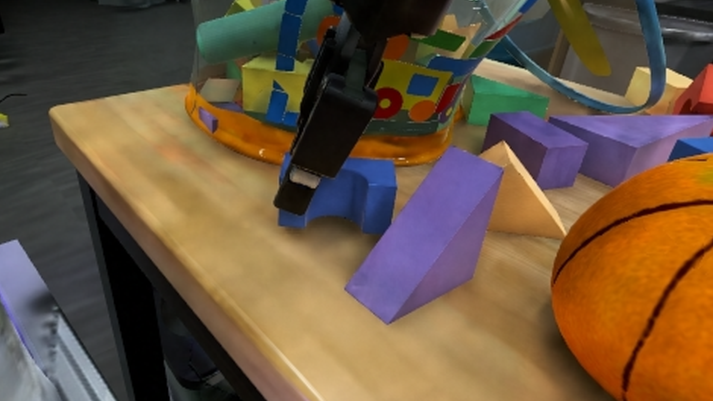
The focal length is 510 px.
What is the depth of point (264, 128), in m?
0.424
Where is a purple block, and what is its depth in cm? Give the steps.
Location: (411, 271)
Opposite edges: (380, 319), (495, 164)
Apparent span = sqrt((495 - 380)**2 + (319 - 164)**2) = 193 px
Physical span ~ 10.3 cm
Depth = focal length * physical span / apparent span = 510 * 10.3 / 193 = 27.2 cm
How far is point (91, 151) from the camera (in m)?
0.443
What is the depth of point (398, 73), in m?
0.392
